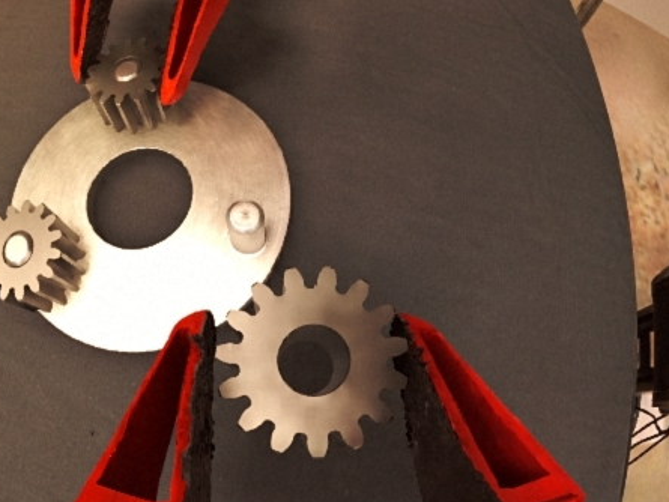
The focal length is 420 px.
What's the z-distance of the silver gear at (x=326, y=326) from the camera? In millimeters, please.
Looks like 90 mm.

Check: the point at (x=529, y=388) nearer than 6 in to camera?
no

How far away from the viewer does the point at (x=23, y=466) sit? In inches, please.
5.2 in or so.

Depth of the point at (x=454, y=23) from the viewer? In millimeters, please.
The point at (x=454, y=23) sits about 249 mm away.

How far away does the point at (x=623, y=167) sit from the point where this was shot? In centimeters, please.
Somewhere near 143.4 cm.

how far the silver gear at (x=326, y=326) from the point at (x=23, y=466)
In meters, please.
About 0.161 m apart.

